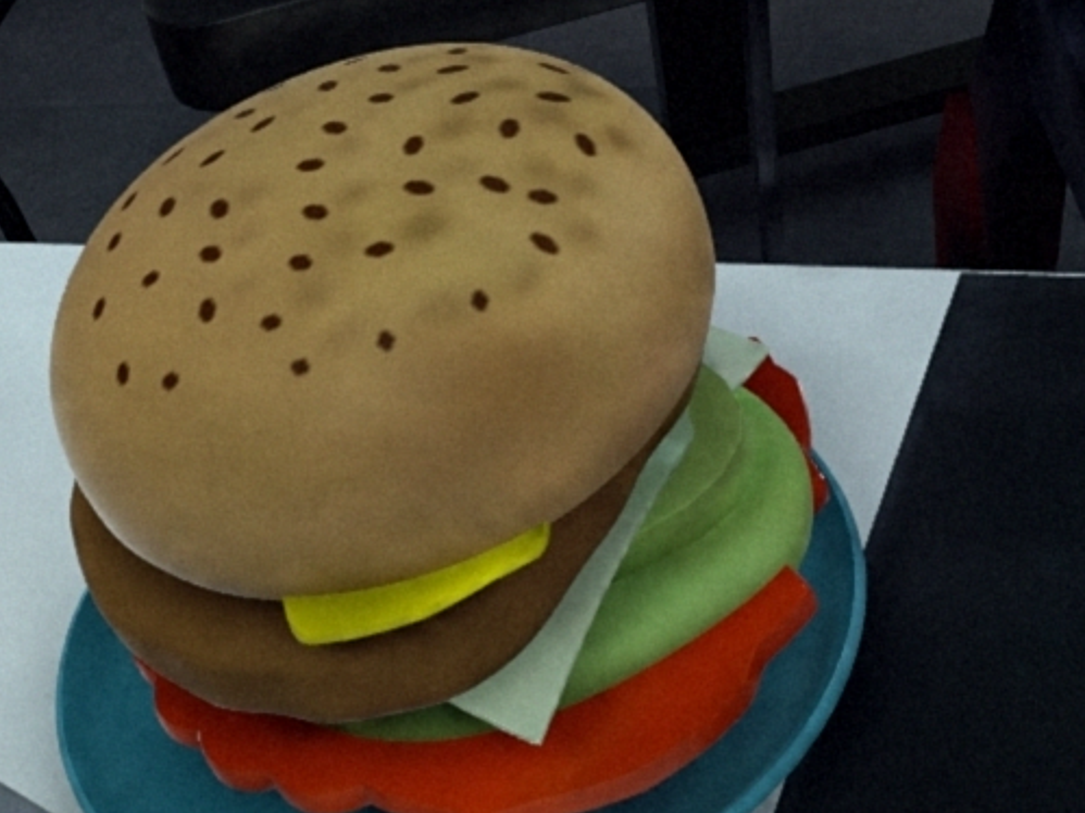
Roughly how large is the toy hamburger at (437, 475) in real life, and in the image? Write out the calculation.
True size ≈ 7.4 cm
Edges: (243, 101), (608, 804)
Size in pixels = sqrt((608 - 243)^2 + (804 - 101)^2) = 792 px
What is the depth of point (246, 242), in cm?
14.6
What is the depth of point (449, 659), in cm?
15.3
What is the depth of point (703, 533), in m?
0.168
